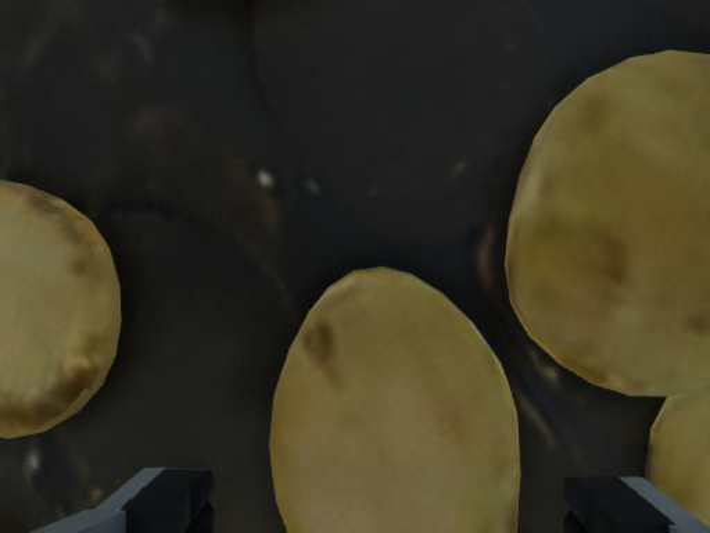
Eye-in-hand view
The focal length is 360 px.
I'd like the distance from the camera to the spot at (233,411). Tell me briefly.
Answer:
Looks like 10.8 centimetres.
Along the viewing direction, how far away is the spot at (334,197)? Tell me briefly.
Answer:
Maybe 10.8 centimetres.
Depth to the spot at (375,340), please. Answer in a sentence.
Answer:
It's about 9.6 centimetres away.
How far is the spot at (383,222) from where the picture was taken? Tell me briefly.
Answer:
Close to 10.7 centimetres.
